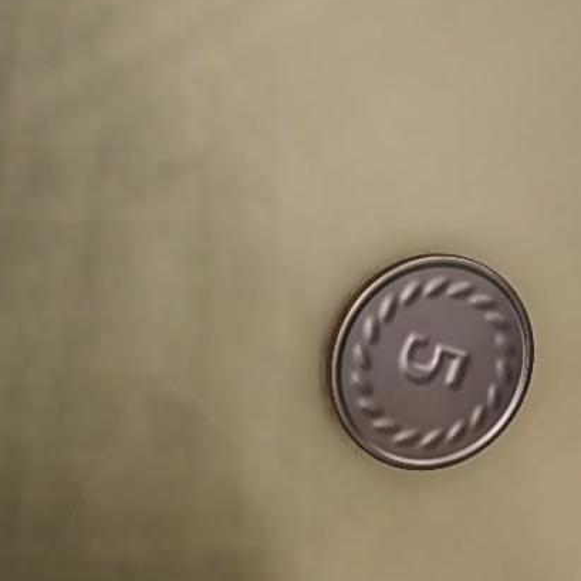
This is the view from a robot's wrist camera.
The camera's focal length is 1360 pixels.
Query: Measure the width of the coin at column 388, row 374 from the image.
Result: 0.024 m
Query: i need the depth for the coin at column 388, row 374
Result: 0.148 m
